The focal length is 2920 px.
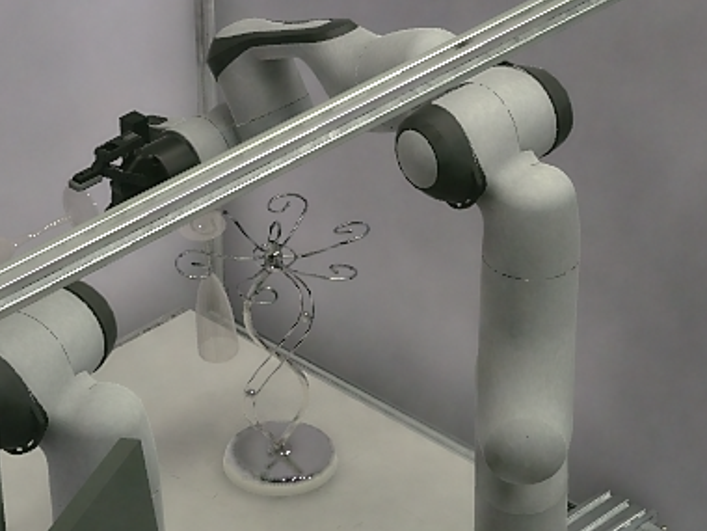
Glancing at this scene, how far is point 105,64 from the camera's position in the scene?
3.96 meters

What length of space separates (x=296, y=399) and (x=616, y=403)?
0.49 meters

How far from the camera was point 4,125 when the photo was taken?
387.0 cm

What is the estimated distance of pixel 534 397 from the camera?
3.26m

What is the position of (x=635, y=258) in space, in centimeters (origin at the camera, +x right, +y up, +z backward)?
(34.9, 0.9, -361.1)

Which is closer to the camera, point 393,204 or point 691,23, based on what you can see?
point 691,23

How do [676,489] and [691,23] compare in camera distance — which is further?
[676,489]

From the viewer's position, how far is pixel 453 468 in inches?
151.91

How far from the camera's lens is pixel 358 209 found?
3.97 meters

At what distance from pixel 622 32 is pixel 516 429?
0.53m

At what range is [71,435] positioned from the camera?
2834 millimetres

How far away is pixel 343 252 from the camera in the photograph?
4033mm

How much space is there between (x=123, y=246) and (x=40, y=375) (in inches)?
15.65

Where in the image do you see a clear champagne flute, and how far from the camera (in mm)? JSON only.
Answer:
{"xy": [211, 308], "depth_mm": 3791}

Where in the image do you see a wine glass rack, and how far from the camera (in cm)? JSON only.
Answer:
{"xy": [287, 470], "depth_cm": 382.0}

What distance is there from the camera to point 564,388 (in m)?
3.29

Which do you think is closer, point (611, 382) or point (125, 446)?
point (125, 446)

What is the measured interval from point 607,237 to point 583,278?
0.09 meters

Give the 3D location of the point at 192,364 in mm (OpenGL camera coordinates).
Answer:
(-224, -138, -4080)
